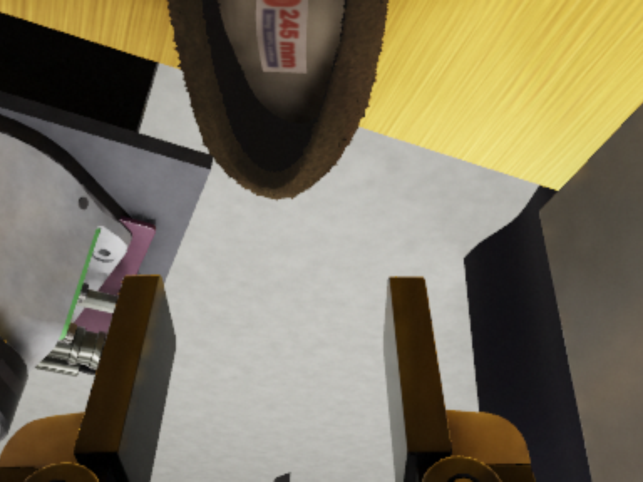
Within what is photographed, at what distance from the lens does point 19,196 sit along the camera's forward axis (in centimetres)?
38.2

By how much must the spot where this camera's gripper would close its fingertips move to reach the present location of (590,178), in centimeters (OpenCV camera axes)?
(9.2, -3.2, 7.5)

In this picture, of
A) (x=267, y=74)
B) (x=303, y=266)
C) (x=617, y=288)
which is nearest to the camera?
(x=617, y=288)

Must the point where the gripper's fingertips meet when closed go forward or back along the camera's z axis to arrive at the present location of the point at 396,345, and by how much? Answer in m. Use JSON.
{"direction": "back", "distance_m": 0.021}

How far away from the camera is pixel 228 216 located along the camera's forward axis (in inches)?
64.53

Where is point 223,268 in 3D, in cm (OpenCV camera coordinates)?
(-25.6, 7.2, 181.1)

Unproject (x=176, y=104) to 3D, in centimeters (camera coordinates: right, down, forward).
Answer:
(-28.5, -26.9, 136.7)

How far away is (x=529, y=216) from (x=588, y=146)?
1167mm

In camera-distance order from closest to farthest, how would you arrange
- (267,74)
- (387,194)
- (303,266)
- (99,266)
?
(267,74) → (99,266) → (387,194) → (303,266)

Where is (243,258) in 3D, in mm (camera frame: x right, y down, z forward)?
(-199, 45, 1772)

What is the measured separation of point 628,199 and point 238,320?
1870 millimetres

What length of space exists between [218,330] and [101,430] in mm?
1997

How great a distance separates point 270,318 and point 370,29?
1775 mm

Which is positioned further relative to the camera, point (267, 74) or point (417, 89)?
point (417, 89)

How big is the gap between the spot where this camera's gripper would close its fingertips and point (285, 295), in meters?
1.770

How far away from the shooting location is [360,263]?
1.768 m

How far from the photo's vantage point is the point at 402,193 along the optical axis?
5.076 feet

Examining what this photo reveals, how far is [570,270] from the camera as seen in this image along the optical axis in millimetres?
213

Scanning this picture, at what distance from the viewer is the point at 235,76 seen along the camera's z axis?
31.4 centimetres

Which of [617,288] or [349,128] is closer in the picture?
[617,288]

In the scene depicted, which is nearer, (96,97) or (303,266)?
(96,97)

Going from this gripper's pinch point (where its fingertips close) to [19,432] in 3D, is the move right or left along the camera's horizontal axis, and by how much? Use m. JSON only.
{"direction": "left", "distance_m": 0.039}

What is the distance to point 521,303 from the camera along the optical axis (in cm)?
147.4

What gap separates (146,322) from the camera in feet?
0.401

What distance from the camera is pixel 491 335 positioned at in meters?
1.516

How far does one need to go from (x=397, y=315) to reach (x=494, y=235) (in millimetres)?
1560

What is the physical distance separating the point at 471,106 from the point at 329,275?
4.756ft
